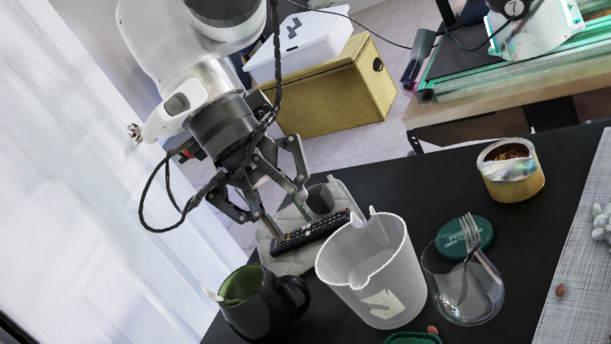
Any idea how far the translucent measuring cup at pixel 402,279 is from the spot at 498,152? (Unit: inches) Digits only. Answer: 11.7
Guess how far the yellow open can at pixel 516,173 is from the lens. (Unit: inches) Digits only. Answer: 30.5
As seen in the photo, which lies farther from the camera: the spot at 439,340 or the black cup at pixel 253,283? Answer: black cup at pixel 253,283
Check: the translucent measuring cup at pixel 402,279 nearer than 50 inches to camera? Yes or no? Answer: yes
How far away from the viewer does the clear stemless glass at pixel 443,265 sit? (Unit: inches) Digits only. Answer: 27.8
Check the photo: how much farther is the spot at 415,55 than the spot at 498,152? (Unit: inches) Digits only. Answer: 18.6
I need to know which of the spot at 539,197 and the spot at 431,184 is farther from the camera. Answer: spot at 431,184
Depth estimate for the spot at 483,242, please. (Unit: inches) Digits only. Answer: 30.4
